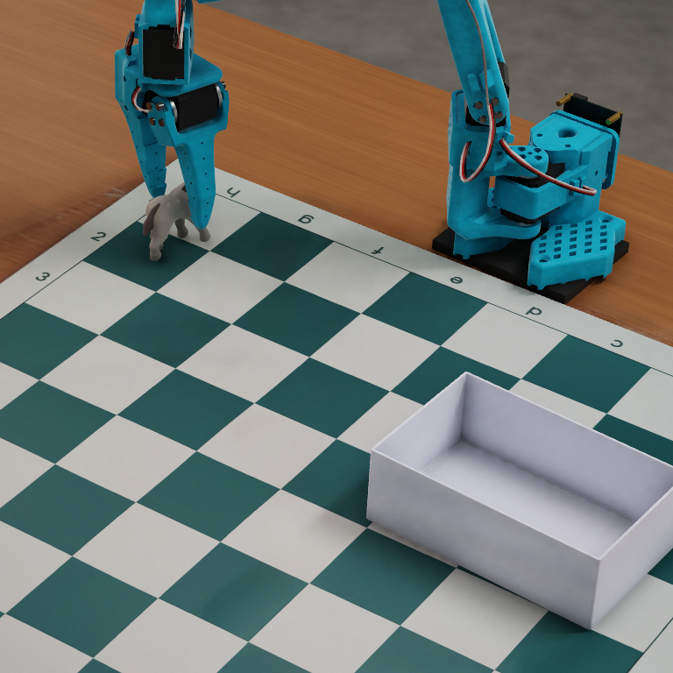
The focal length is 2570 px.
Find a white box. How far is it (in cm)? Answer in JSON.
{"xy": [598, 514], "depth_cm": 142.4}
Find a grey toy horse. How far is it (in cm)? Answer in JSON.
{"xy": [158, 219], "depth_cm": 159.6}
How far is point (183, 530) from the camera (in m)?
1.40
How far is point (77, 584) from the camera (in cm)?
136.3
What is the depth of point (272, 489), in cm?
143.4
